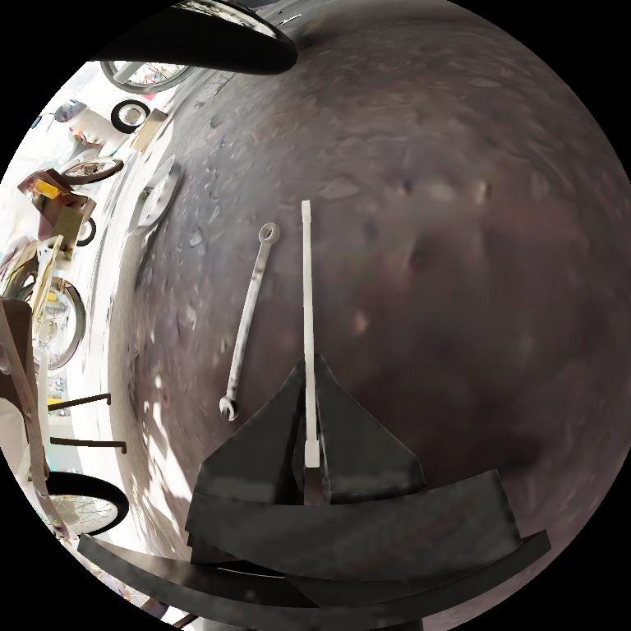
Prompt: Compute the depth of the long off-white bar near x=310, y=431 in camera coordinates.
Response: It's about 0.094 m away.

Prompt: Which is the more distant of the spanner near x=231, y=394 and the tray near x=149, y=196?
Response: The tray, it's more distant.

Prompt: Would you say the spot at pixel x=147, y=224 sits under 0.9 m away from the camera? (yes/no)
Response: Yes

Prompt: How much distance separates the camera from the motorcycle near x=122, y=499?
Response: 0.410 m, roughly.

